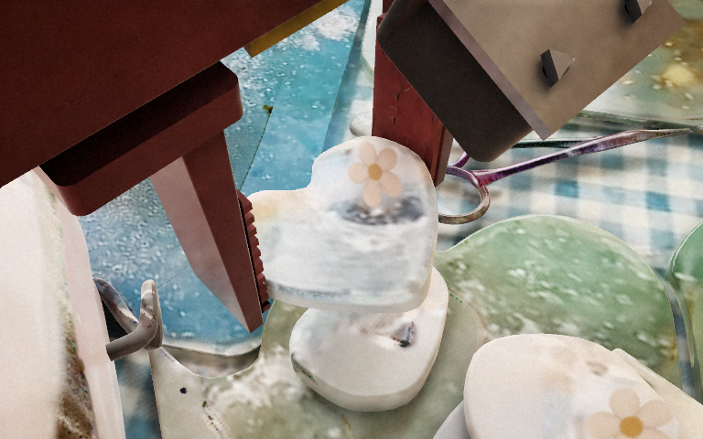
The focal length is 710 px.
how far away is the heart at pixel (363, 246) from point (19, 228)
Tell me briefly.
Just about 7.2 centimetres.
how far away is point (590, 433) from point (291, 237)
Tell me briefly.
Just about 8.6 centimetres.
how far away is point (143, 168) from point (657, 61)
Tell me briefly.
Just about 23.9 centimetres.
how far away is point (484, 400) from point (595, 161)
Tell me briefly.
Just about 11.2 centimetres.
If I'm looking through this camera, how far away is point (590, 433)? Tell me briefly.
About 17.0 centimetres.
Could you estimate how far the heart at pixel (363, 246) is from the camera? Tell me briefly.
Close to 15.7 centimetres.
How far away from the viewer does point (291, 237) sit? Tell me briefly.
Close to 16.2 centimetres.
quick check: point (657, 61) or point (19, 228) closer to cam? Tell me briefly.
Point (19, 228) is closer.
